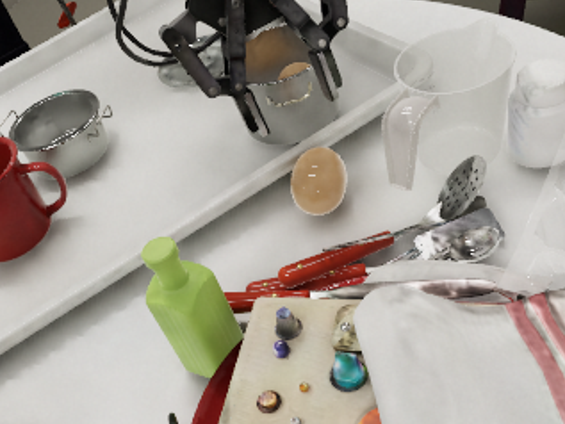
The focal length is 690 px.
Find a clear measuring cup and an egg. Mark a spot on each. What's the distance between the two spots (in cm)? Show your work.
Clear measuring cup: at (428, 118), depth ≈ 50.1 cm
Egg: at (309, 173), depth ≈ 53.0 cm
Offset across the image ≈ 9.0 cm
Depth offset = 53.0 - 50.1 = 2.9 cm
Total distance = √(offset across the image² + depth offset²) = √(9.0² + 2.9²) = 9.5 cm
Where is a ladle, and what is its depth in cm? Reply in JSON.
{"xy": [466, 244], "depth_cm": 48.1}
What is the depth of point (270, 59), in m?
0.655
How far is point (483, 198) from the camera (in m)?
0.515
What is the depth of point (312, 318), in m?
0.426
